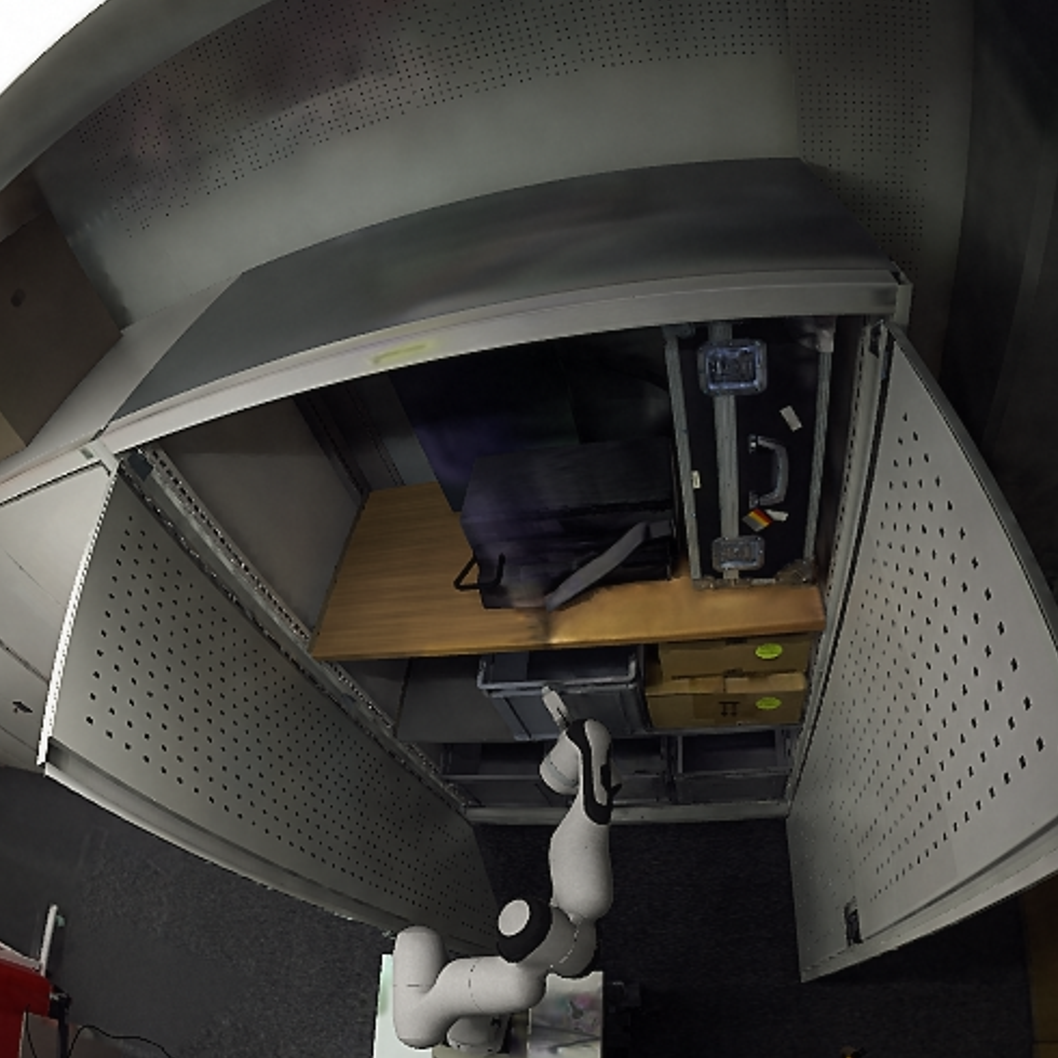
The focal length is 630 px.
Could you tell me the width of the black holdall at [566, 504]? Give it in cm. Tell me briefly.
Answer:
Looks like 47.9 cm.
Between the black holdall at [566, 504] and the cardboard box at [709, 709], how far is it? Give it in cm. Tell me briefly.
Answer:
Just about 67.1 cm.
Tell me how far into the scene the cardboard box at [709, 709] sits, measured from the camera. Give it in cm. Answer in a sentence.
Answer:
The camera is 164.0 cm from the cardboard box at [709, 709].
